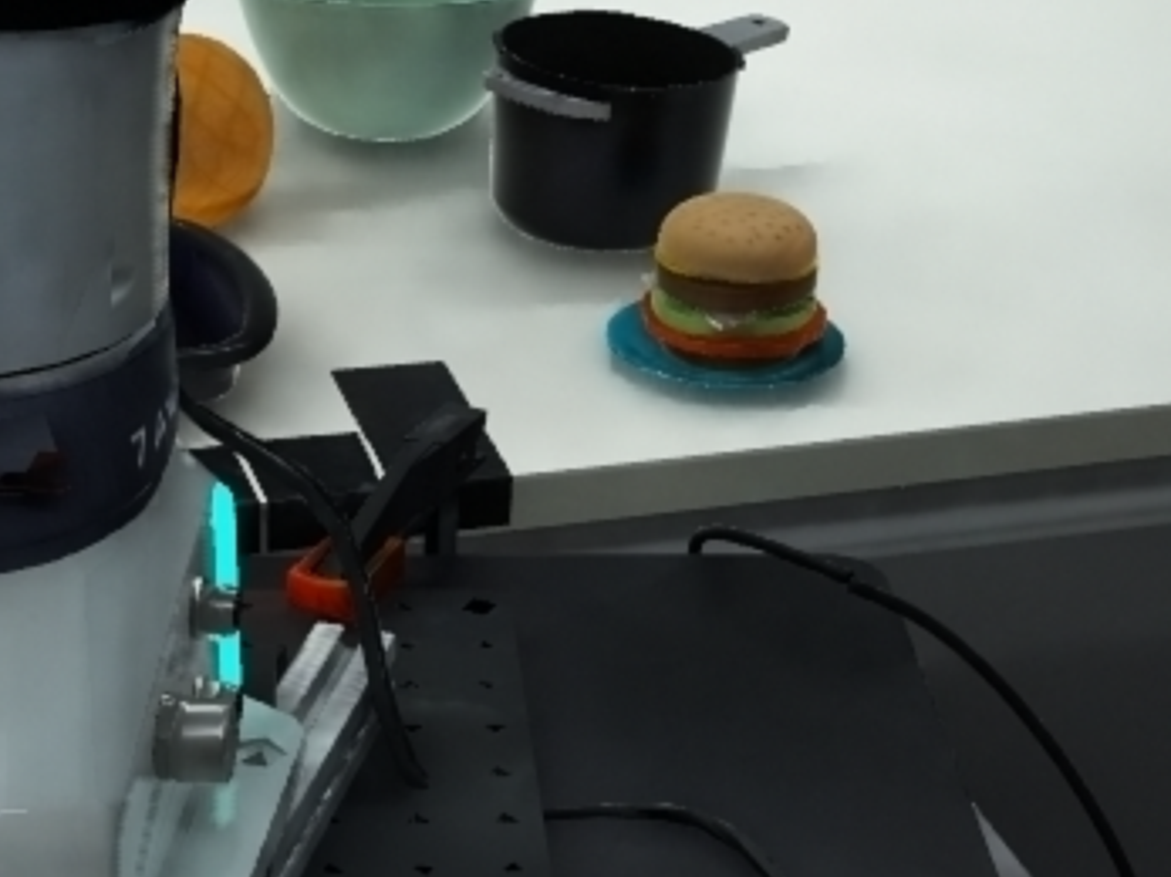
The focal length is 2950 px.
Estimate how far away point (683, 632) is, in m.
0.982
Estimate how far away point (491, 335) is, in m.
1.286
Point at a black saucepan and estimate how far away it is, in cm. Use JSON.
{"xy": [595, 109], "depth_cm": 131.9}
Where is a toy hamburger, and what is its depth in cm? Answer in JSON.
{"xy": [754, 264], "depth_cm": 122.0}
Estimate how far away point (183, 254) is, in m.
1.302
